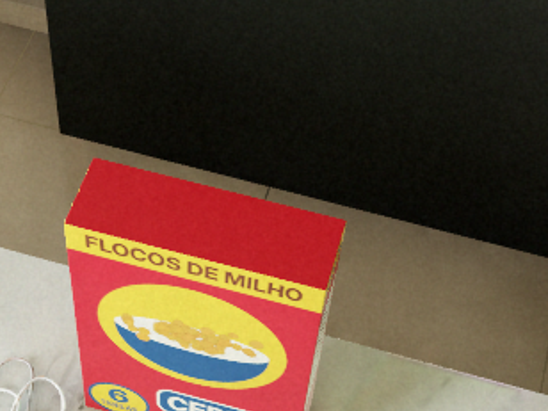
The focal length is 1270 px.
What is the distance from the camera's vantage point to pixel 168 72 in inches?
94.42

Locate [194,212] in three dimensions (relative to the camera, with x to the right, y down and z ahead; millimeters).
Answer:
(-64, 6, 1020)

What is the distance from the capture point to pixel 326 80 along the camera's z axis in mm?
2304

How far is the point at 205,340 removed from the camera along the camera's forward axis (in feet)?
3.57

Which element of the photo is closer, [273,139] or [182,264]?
[182,264]

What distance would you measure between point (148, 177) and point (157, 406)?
0.897 ft

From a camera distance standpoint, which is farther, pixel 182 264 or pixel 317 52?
pixel 317 52

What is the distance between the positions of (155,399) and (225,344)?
148 millimetres

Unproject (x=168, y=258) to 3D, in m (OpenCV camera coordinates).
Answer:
(-0.084, 0.042, 1.005)

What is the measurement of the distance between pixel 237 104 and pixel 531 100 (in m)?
0.55

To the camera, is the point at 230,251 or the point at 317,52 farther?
the point at 317,52

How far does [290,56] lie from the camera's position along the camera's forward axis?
2.28 metres

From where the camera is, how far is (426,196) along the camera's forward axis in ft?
8.13

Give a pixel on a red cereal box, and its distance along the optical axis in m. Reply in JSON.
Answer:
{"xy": [145, 269], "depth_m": 1.026}

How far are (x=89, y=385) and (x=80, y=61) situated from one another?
1325 millimetres

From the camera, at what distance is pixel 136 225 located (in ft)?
3.31

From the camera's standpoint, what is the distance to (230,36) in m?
2.28

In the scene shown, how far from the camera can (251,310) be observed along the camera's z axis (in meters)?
1.03
